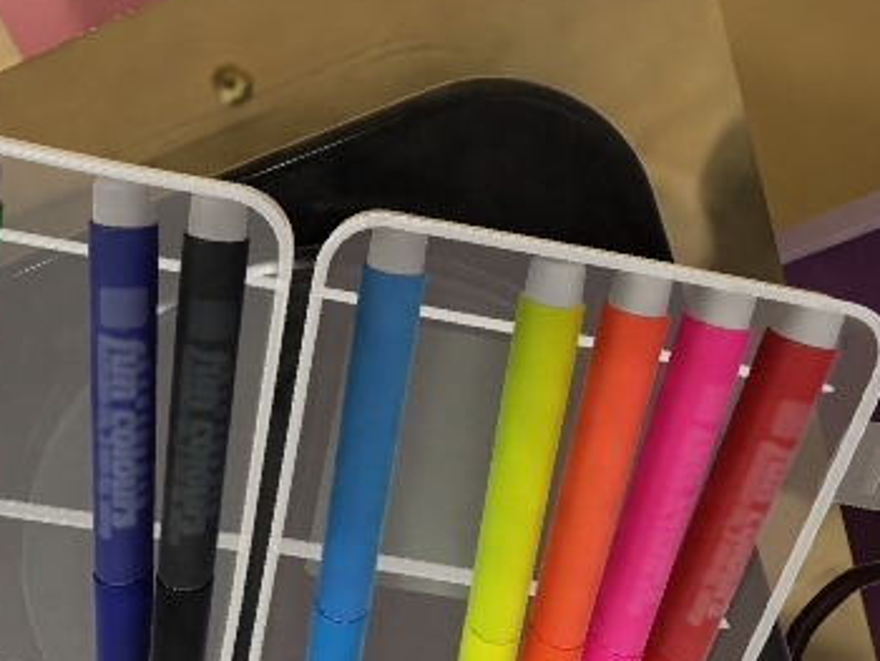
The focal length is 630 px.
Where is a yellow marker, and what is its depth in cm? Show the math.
Position in the image: (501, 569)
Opposite edges: (495, 444), (555, 456)
Size in the image = √((555 − 495)² + (456 − 444)²) = 61 px
True size ≈ 1.1 cm
Depth = focal length × true size / size in the image = 630 × 1.1 / 61 = 11.4 cm
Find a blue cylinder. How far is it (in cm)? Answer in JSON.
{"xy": [343, 657], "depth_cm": 13.0}
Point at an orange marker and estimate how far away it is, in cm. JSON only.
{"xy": [614, 340], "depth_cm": 11.2}
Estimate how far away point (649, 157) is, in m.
0.173
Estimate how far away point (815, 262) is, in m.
1.052
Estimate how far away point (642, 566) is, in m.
0.125
